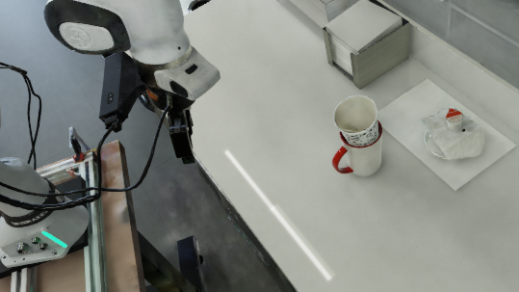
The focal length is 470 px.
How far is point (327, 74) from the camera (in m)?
1.238
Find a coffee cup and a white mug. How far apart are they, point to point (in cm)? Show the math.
Coffee cup: pixel (362, 108), depth ~ 95.9 cm
White mug: pixel (363, 165), depth ~ 100.5 cm
Offset across the image ~ 11.3 cm
Depth offset = 100.5 - 95.9 = 4.6 cm
Distance = sqrt(offset across the image**2 + depth offset**2) = sqrt(11.3**2 + 4.6**2) = 12.2 cm
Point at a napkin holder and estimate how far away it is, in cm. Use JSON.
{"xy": [368, 62], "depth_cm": 113.9}
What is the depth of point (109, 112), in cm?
68.7
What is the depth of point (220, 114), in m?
1.218
